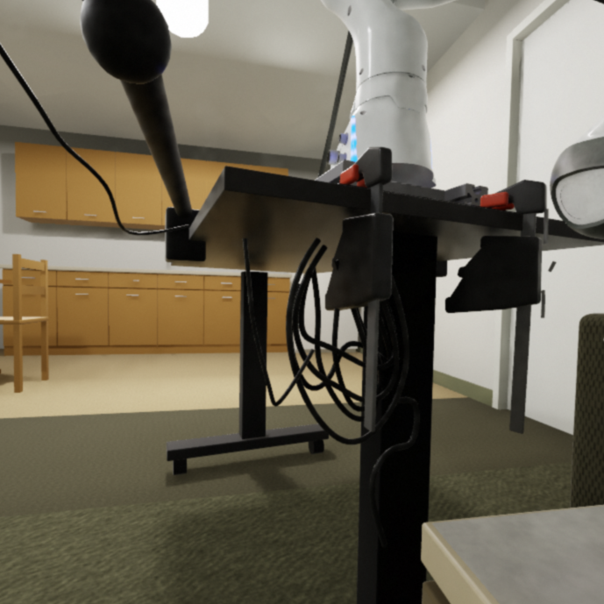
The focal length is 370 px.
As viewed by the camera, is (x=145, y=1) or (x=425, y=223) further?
(x=425, y=223)

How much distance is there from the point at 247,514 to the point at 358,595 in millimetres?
572

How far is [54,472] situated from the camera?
131.5 centimetres

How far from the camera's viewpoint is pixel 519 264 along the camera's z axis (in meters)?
0.48

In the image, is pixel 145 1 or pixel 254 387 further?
pixel 254 387

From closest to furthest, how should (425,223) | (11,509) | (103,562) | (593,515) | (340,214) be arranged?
(593,515) → (340,214) → (425,223) → (103,562) → (11,509)

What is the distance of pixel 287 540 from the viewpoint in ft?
3.12

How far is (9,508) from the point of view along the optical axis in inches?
42.91

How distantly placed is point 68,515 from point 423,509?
1023mm

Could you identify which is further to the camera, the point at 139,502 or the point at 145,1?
the point at 139,502

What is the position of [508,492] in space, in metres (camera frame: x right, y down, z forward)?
(0.684, 0.629, 1.199)

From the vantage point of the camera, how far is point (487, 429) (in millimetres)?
1796

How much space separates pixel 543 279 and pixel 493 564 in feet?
6.76

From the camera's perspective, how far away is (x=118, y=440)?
63.70 inches

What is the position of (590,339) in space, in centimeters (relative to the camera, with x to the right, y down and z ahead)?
(61.7, 8.1, 78.1)

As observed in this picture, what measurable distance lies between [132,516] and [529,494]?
1.23m

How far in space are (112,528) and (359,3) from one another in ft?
4.21

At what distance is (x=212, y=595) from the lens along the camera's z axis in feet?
2.52

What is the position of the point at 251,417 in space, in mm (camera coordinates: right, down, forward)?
(-188, 432, 1388)

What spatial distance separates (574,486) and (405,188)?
2.533ft

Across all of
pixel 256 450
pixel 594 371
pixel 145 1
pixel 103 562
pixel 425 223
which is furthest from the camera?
pixel 256 450

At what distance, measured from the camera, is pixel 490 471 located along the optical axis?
1.35 meters

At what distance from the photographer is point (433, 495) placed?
1174 mm
